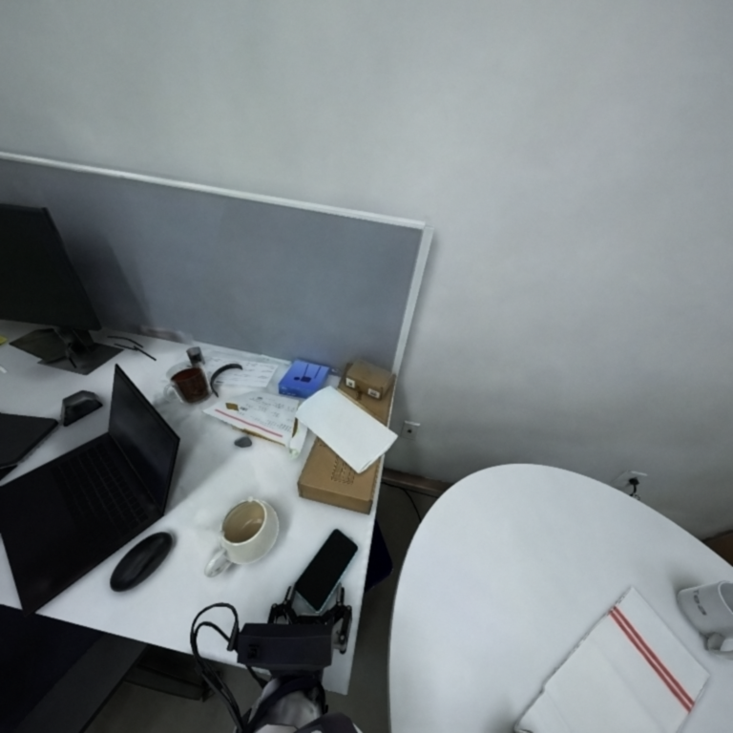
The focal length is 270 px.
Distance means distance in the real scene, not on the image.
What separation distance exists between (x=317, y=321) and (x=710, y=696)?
115.0 centimetres

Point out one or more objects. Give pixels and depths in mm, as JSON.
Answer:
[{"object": "phone", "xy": [325, 572], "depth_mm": 564}, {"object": "laptop", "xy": [90, 501], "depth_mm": 618}, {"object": "white paper", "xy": [357, 440], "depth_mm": 701}, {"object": "long brown cardboard box", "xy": [338, 476], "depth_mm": 648}, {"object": "small brown box", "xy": [365, 373], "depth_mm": 852}, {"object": "black wedge", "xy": [90, 404], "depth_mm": 786}]

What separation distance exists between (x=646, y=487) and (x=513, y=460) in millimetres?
552

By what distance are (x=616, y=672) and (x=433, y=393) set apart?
740mm

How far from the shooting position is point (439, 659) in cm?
49.3

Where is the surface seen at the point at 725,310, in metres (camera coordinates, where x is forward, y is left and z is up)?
(0.675, -0.895, 0.139)

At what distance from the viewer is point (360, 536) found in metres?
0.629

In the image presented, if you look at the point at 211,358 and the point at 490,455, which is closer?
the point at 211,358

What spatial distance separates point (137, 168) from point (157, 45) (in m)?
0.276

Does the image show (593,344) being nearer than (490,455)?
Yes

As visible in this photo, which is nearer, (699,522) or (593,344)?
(593,344)

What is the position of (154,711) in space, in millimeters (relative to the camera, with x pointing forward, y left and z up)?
(859, 674, -1095)

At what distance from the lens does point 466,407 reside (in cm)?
105.6

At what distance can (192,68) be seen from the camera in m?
0.574

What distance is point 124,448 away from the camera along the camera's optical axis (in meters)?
0.694

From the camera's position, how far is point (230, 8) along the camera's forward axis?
51.0 centimetres

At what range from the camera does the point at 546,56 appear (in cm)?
47.6

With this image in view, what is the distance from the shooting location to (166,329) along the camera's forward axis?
1034 millimetres
